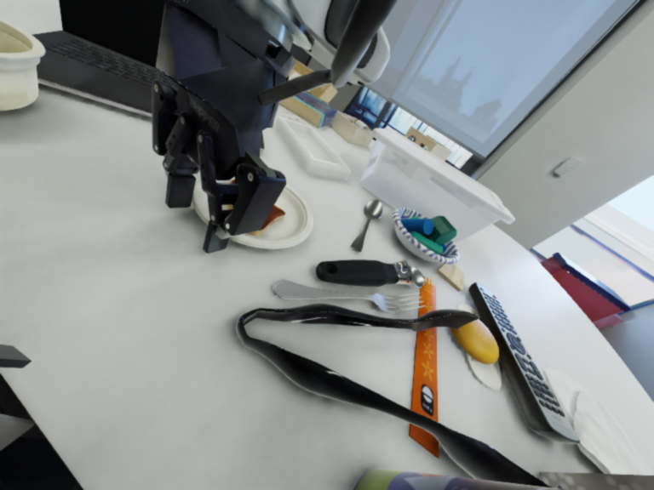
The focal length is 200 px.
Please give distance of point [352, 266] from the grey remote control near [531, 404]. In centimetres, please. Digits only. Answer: 24.9
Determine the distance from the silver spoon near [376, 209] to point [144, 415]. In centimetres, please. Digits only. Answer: 40.8
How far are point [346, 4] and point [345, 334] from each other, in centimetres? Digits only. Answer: 23.8
